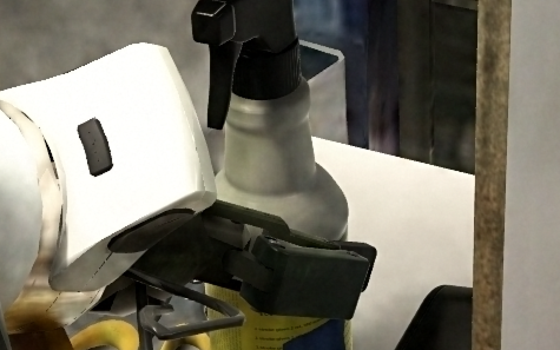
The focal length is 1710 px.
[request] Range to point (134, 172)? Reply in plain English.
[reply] 606 mm or so.
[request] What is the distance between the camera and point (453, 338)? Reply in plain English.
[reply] Point (453, 338) sits about 801 mm away.
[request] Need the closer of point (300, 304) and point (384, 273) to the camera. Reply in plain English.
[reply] Looks like point (300, 304).
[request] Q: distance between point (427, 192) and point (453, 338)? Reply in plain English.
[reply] Approximately 210 mm.
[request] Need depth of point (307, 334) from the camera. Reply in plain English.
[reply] Maybe 782 mm.
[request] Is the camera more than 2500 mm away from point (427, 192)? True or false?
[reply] False
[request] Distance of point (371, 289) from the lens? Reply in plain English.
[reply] Roughly 926 mm from the viewpoint.
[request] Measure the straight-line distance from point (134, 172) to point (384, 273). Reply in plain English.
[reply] Straight line: 353 mm.
